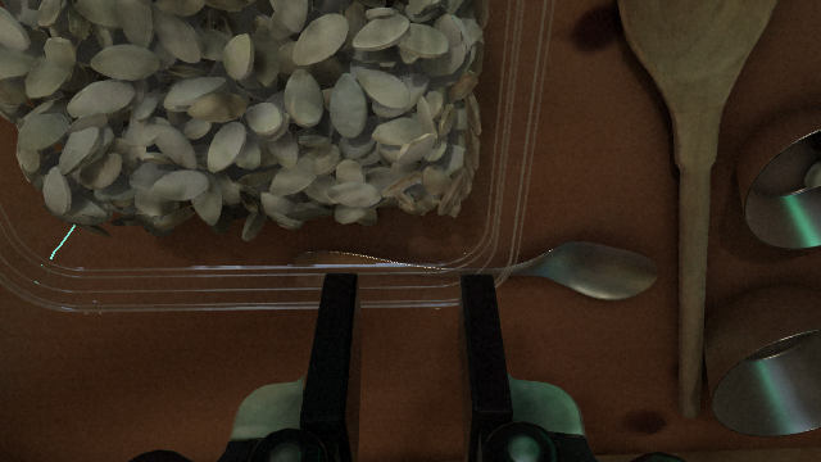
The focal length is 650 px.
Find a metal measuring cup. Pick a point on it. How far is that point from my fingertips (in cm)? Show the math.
Where the fingertips would meet: at (407, 305), depth ≈ 14.0 cm
Metal measuring cup: at (774, 220), depth ≈ 28.0 cm
Forward = object depth - fingertip depth = 28.0 - 14.0 = 14.0 cm
Right of the fingertips ≈ 15.7 cm
Down from the fingertips ≈ -2.1 cm
Straight-line distance = √(forward² + right² + down²) = √(14.0² + 15.7² + (-2.1)²) = 21.1 cm
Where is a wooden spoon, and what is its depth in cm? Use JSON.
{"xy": [708, 39], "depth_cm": 23.3}
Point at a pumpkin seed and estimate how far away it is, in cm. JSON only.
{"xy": [303, 90], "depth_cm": 19.9}
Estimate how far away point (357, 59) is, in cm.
20.0
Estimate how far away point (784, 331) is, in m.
0.291
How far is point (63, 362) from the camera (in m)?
0.352
